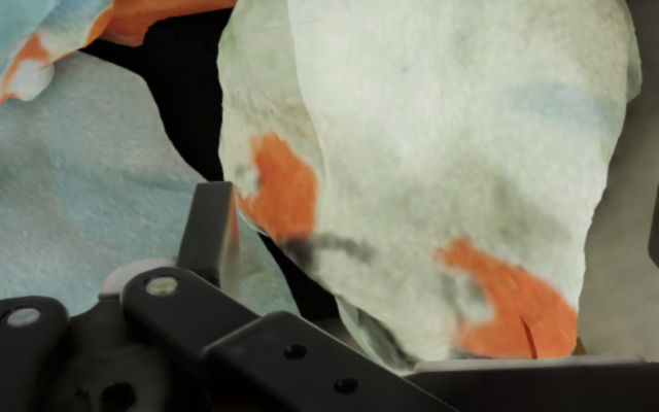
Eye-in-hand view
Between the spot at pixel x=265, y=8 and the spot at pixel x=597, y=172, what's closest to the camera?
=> The spot at pixel x=265, y=8
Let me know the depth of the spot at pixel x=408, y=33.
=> About 171 mm
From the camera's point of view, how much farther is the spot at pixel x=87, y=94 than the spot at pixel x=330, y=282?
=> About 59 mm
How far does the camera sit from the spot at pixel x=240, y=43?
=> About 163 mm
